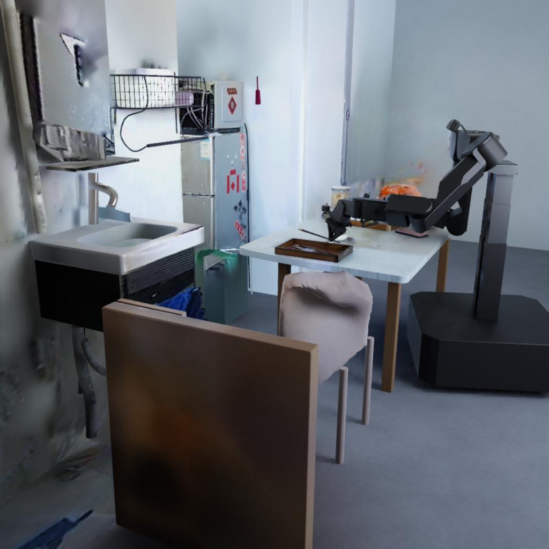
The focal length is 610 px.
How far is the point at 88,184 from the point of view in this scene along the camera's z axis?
1.917 meters

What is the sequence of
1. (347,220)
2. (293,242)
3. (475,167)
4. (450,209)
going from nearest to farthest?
(475,167)
(347,220)
(293,242)
(450,209)

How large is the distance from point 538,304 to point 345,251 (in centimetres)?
105.4

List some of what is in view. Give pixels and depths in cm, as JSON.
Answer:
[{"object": "dark brown wooden tray", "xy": [340, 252], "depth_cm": 255.5}]

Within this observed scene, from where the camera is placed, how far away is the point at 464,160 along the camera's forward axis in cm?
228.8

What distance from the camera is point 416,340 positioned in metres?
2.673

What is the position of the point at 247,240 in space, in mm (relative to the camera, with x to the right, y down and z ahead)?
(-159, -200, 3639)

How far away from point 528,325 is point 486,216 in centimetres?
50.2

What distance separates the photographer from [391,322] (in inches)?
97.14

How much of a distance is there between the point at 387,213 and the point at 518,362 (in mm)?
837

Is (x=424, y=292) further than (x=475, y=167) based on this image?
Yes

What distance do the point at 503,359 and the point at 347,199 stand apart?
90.6 centimetres

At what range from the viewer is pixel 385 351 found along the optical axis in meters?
2.514

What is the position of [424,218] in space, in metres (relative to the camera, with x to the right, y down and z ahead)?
(0.543, -0.202, 2.196)

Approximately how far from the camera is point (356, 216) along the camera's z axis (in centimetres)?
236.1

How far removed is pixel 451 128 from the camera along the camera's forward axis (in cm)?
245.9

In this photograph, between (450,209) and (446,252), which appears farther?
(446,252)

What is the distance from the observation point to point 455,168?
7.476 feet
